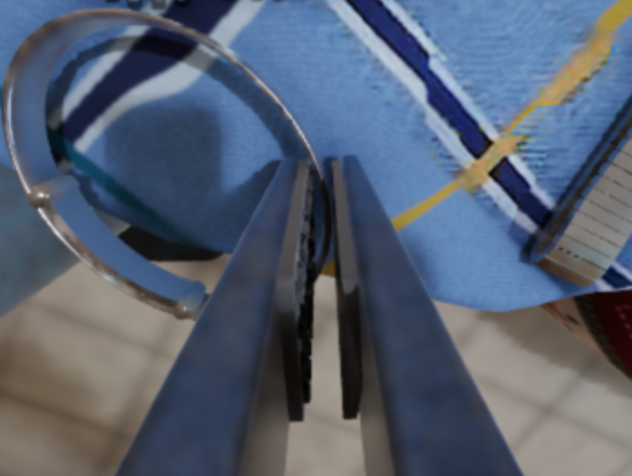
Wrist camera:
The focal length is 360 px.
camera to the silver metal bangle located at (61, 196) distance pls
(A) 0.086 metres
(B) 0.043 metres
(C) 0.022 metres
A
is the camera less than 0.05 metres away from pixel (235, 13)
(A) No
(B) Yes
A
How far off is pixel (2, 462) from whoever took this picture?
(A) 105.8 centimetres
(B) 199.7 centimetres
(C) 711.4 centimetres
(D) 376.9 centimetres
A
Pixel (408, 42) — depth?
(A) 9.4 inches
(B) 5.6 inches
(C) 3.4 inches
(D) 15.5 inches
C
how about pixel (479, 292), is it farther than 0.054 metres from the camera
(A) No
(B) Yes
B
